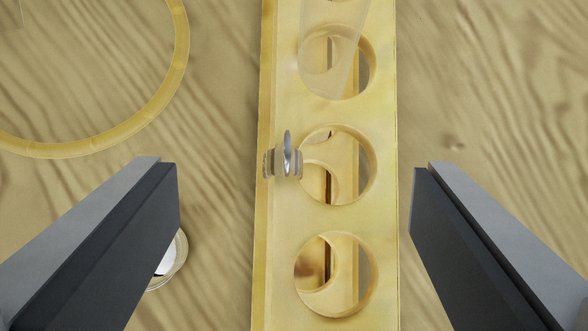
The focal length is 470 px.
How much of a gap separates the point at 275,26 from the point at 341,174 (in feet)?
0.28

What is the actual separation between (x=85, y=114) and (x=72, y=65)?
3.1 cm

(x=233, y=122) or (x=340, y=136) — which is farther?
(x=233, y=122)

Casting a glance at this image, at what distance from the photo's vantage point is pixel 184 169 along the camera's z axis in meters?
0.28

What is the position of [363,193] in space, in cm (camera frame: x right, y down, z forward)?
(2.4, 1.0, 16.2)

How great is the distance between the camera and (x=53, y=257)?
5.0 cm

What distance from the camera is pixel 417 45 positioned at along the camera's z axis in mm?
312

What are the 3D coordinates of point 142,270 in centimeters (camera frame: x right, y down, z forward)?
(-2.1, 1.4, 6.5)

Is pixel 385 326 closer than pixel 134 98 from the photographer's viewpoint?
Yes

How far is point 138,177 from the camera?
0.07m

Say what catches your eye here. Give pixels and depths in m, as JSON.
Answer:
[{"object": "yellow rubber tube", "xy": [60, 152], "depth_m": 0.270}]

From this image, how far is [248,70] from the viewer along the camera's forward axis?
29.8 centimetres

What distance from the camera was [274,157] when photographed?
13.7cm

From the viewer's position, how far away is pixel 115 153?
0.28 metres

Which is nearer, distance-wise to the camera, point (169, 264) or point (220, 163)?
point (169, 264)

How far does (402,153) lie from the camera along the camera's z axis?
30.0 centimetres

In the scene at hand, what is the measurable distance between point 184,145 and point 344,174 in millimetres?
107

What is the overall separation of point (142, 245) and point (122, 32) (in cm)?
26.2
